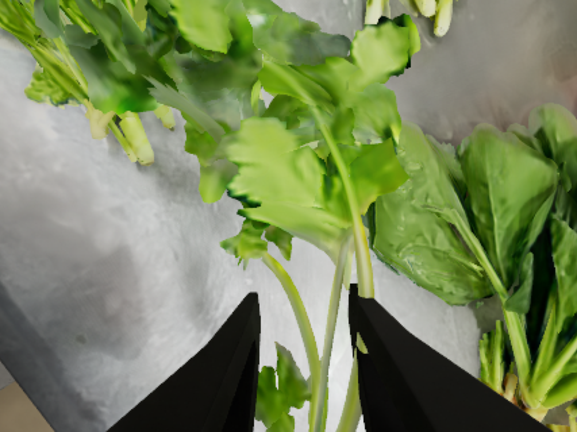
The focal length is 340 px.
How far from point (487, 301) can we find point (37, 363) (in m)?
0.31

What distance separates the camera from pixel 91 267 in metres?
0.20

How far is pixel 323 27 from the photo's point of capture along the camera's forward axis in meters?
0.24

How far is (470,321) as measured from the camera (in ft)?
0.87

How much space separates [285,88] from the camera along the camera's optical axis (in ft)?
0.31

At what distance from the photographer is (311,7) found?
0.790ft

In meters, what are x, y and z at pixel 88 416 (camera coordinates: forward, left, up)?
(0.202, 0.116, -0.117)

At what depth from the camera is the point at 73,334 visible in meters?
0.20

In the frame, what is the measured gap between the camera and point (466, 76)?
270mm

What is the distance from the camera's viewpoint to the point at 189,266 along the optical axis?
218 millimetres

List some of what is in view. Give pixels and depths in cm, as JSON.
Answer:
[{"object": "small herb sprig", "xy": [306, 165], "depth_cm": 9.3}]

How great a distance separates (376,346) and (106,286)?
18.3cm

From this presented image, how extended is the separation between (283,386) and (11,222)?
7.23 inches

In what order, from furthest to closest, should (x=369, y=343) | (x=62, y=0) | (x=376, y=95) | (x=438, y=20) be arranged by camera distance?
(x=438, y=20) → (x=62, y=0) → (x=376, y=95) → (x=369, y=343)

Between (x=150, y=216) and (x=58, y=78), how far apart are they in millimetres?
91

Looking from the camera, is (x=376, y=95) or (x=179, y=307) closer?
(x=376, y=95)

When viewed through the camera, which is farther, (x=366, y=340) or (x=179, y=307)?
(x=179, y=307)

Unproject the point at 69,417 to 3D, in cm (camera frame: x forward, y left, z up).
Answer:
(19.9, 12.5, -11.6)
